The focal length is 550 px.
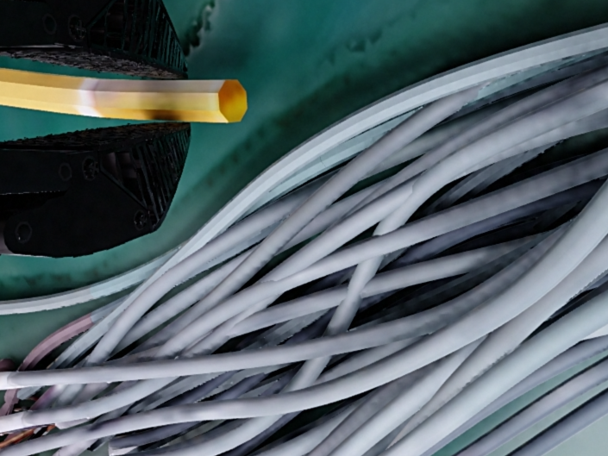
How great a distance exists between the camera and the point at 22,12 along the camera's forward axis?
0.111m

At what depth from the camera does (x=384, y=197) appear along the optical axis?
0.525 ft

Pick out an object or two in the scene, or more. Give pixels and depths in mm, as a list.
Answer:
- yellow v-shaped bar (11, 84): 216 mm
- single grey cable (138, 276): 242 mm

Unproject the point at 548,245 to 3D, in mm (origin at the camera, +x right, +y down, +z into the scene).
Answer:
(56, 4, 119)

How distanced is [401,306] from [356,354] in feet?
0.089

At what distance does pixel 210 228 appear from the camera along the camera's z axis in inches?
8.20

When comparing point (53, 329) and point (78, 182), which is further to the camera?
point (53, 329)

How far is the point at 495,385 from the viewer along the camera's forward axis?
123 millimetres

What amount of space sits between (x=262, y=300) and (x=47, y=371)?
12.2 cm

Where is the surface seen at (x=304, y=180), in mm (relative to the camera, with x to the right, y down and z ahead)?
(1, -17, 193)

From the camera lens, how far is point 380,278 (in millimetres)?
174

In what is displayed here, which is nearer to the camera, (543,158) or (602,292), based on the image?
(602,292)

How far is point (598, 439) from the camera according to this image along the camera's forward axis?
172mm

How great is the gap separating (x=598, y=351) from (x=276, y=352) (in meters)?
0.101

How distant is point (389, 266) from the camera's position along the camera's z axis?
7.09 inches

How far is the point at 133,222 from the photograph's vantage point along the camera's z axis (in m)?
0.151

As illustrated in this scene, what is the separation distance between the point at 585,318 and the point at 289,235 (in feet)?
0.347

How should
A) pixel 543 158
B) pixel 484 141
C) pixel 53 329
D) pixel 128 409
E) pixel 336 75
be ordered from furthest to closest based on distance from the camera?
pixel 53 329 → pixel 128 409 → pixel 336 75 → pixel 543 158 → pixel 484 141
